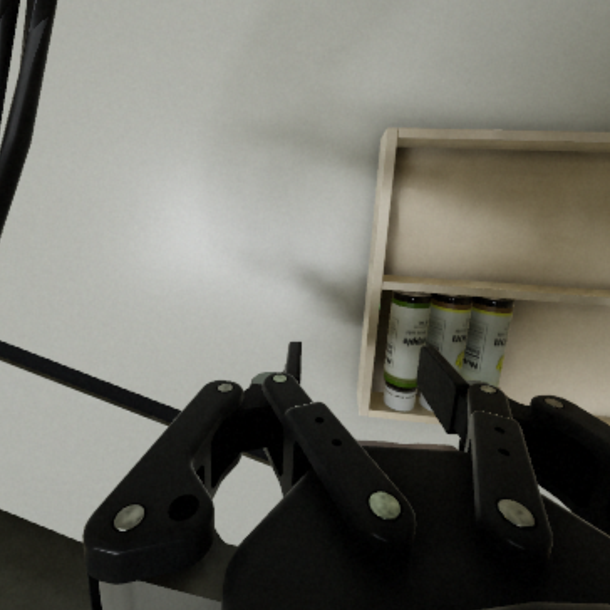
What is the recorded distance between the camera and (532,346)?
221 mm

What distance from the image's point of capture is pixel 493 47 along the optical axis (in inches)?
6.97

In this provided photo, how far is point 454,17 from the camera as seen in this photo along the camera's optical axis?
0.17 meters

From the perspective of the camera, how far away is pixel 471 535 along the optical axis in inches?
2.73

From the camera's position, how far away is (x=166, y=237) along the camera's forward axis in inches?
8.92

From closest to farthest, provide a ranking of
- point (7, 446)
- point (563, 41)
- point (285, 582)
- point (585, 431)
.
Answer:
point (285, 582), point (585, 431), point (563, 41), point (7, 446)

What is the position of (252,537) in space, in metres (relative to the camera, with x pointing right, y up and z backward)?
(-0.011, -0.044, -0.067)

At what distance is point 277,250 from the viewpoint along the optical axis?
0.728 ft

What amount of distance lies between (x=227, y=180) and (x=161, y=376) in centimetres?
16.1

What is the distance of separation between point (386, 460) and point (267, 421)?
1.65 inches

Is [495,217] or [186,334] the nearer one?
[495,217]

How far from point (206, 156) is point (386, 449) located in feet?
0.67

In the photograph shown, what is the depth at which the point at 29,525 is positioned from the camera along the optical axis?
363mm

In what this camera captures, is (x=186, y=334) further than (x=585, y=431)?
Yes

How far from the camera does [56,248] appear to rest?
0.24 meters

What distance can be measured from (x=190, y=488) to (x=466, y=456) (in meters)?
0.07

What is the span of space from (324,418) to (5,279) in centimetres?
29.5

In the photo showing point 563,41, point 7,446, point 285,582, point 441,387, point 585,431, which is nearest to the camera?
point 285,582

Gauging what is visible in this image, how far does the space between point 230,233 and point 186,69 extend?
109 millimetres

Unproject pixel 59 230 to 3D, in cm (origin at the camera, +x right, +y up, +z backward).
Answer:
(-18.5, 5.8, -23.3)

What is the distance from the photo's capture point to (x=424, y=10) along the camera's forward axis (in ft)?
0.57

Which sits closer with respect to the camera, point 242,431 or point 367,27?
point 242,431

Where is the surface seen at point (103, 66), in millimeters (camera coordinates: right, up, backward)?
(-135, 161, -197)
